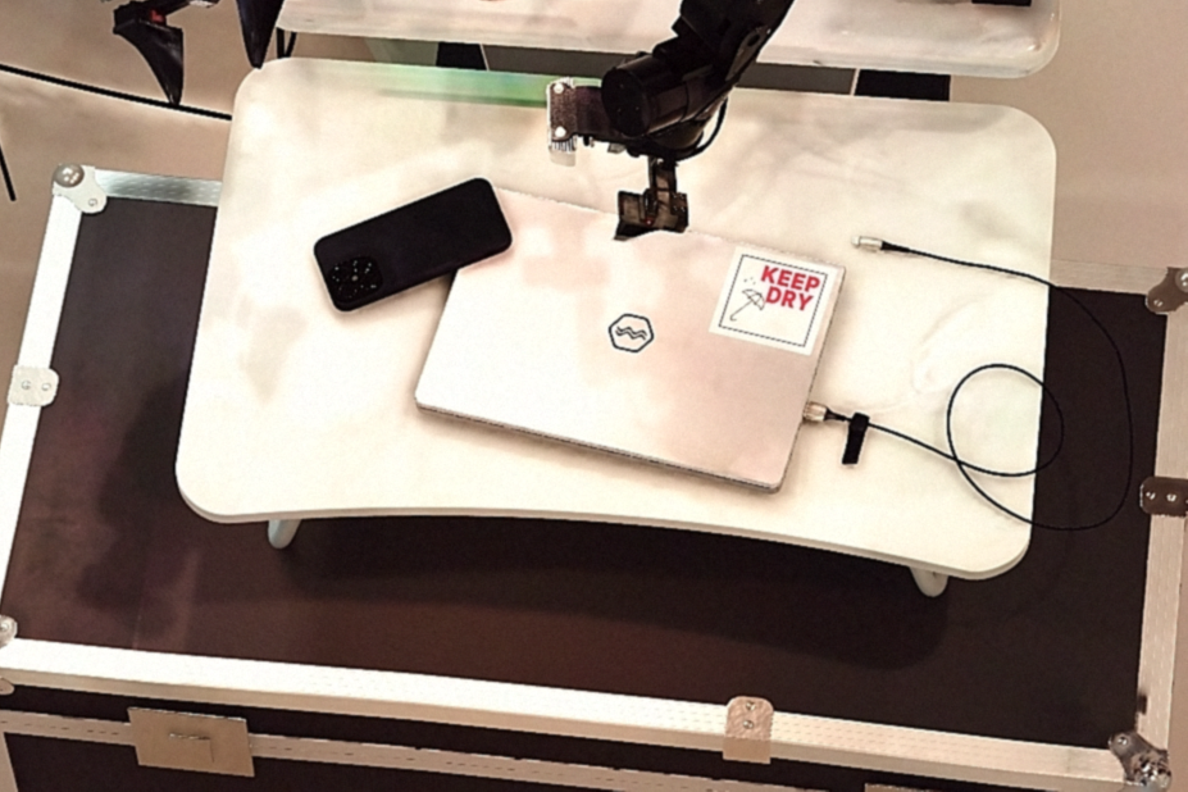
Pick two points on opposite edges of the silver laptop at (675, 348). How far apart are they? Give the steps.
Physical span: about 32.2 cm
Opposite edges: (448, 296), (813, 380)
Span in the image = sqrt((813 - 448)^2 + (380 - 296)^2) = 375 px
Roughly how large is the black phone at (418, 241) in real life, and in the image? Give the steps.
Physical span: about 16.4 cm
Opposite edges: (323, 279), (500, 210)
Span in the image = sqrt((500 - 323)^2 + (279 - 210)^2) = 190 px
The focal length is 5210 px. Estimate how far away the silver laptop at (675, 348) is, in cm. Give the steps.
Depth = focal length * physical span / span in the image = 5210 * 32.2 / 375 = 447.4 cm
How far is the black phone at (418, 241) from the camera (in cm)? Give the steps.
Depth = focal length * physical span / span in the image = 5210 * 16.4 / 190 = 449.7 cm
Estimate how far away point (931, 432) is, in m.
4.40
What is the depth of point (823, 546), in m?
4.36
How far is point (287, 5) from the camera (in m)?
4.58
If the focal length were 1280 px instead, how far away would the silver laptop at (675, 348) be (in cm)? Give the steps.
Depth = focal length * physical span / span in the image = 1280 * 32.2 / 375 = 109.9 cm
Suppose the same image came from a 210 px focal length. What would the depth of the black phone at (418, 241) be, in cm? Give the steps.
Depth = focal length * physical span / span in the image = 210 * 16.4 / 190 = 18.1 cm
